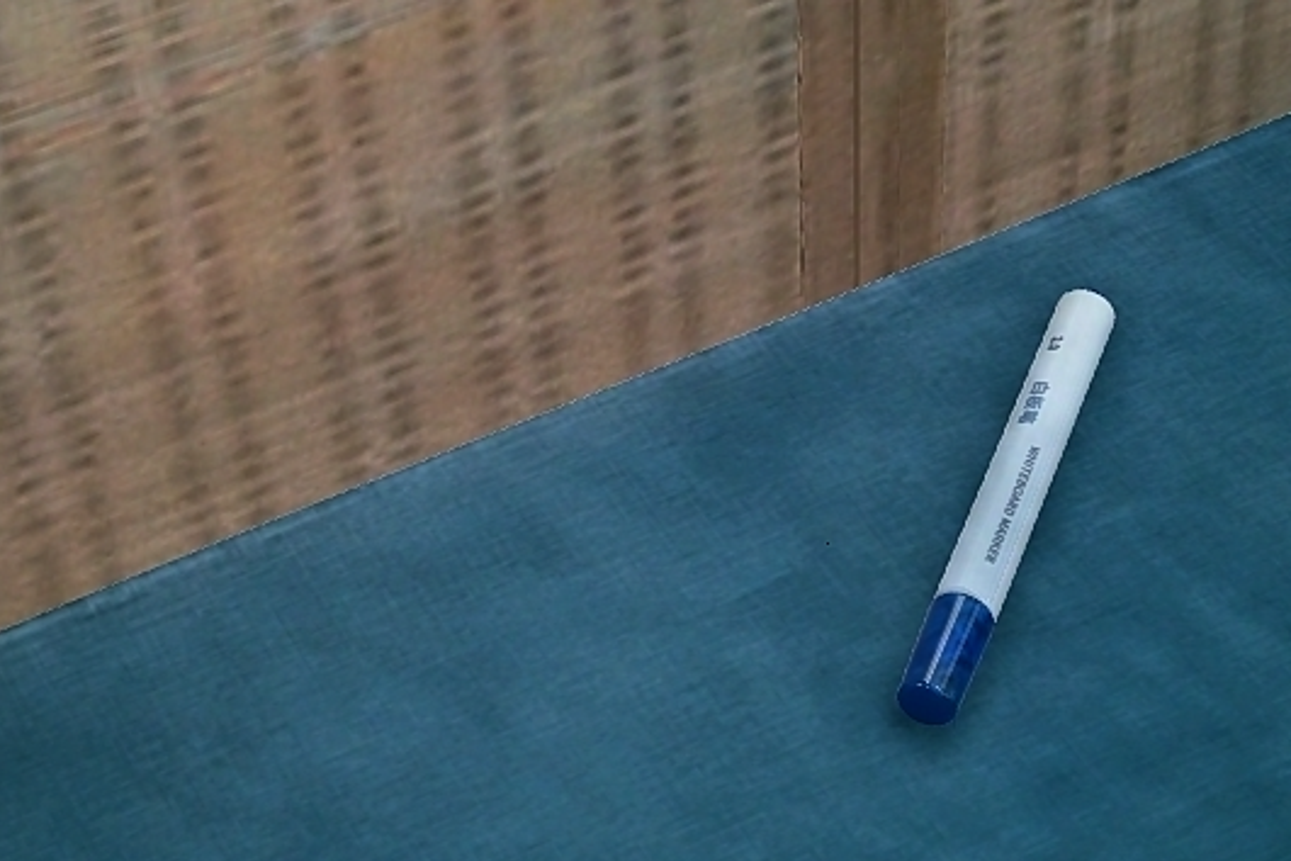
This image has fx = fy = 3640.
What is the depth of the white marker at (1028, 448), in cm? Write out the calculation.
True span ≈ 1.5 cm
Endpoints: (1001, 438), (1059, 461)
Span in pixels = √((1059 - 1001)² + (461 - 438)²) = 62 px
Distance = focal length × true span / span in pixels = 3640 × 1.5 / 62 = 88.1 cm
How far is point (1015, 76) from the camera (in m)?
1.466
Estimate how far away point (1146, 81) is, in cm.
150.5
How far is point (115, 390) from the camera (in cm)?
136.5
